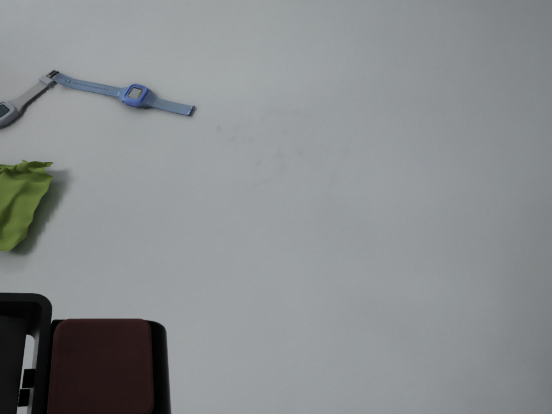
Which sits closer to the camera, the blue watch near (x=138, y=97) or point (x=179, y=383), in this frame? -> point (x=179, y=383)
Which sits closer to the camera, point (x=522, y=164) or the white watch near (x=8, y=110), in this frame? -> point (x=522, y=164)
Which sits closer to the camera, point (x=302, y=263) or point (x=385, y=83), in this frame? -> point (x=302, y=263)
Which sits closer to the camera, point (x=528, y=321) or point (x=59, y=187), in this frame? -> point (x=528, y=321)
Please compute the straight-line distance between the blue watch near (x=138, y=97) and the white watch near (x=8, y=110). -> 183 mm
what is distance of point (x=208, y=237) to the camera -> 504 mm
